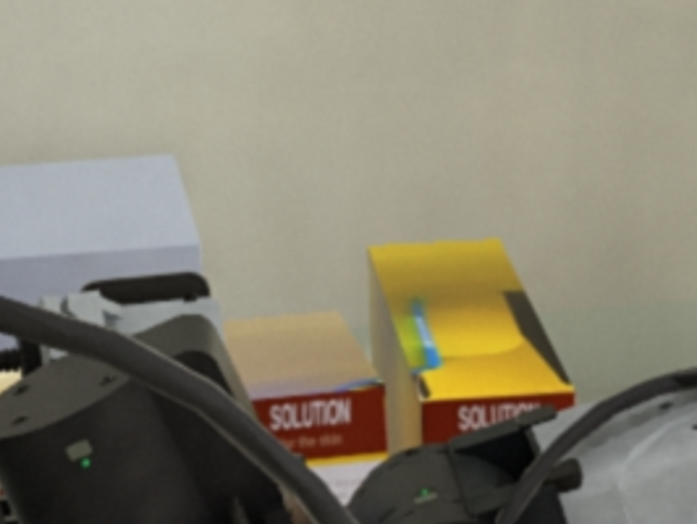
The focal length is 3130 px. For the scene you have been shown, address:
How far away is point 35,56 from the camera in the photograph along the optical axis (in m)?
1.41

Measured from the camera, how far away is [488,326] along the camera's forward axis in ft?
3.78

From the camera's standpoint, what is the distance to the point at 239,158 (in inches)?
56.49

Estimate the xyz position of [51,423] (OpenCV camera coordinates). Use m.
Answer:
(-0.080, 0.043, 0.845)

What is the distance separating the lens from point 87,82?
1.42 meters

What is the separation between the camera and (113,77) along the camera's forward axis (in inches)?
55.79

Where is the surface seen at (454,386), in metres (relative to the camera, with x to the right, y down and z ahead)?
(0.037, 0.043, 1.087)

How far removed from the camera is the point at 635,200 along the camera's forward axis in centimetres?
146.4

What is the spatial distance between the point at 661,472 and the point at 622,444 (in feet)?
0.05

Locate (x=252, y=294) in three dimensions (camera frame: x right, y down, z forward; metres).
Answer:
(-0.044, 0.015, 1.453)

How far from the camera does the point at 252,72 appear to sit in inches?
56.08

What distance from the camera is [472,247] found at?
4.121 feet

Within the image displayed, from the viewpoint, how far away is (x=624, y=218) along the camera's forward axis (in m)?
1.47
